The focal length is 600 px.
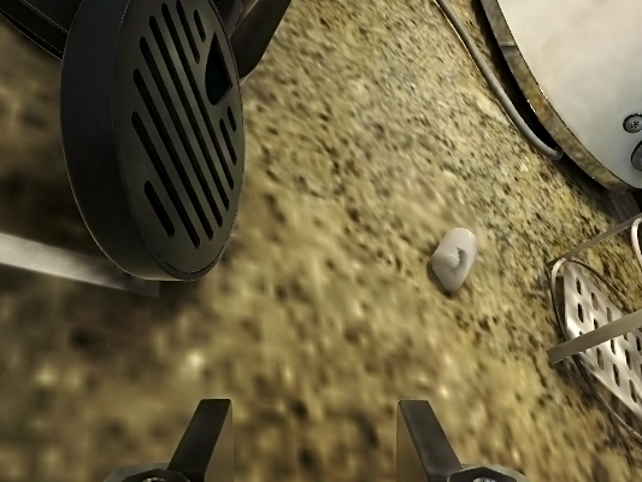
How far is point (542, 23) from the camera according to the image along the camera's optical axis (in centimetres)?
49.3

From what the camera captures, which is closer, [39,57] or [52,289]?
[52,289]

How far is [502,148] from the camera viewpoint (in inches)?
17.49

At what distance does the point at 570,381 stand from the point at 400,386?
142 mm

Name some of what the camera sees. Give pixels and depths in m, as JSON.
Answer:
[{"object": "grey power cord", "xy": [498, 92], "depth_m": 0.485}, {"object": "dark grey slotted disc", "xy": [136, 164], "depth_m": 0.145}, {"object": "wire rack", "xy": [571, 297], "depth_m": 0.360}, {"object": "small rounded cylinder", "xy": [448, 252], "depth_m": 0.290}]

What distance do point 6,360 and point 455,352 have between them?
0.192 m

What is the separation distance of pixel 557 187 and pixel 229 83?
349 millimetres

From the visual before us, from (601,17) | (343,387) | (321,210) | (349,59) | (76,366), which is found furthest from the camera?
(601,17)

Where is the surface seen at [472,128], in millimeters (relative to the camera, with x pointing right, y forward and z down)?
(108, 427, -80)

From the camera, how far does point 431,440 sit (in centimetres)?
11.5

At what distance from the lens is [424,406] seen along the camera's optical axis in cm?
13.1

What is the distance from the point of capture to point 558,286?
1.267 feet

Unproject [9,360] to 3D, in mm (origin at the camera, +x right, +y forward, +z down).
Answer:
(-79, 150, 30)

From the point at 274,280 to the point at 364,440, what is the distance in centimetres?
6.6

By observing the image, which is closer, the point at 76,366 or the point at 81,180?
the point at 81,180

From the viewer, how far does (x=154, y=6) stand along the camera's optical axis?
0.152 meters

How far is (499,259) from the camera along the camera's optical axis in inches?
13.84

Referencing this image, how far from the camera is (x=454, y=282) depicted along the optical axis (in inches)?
11.51
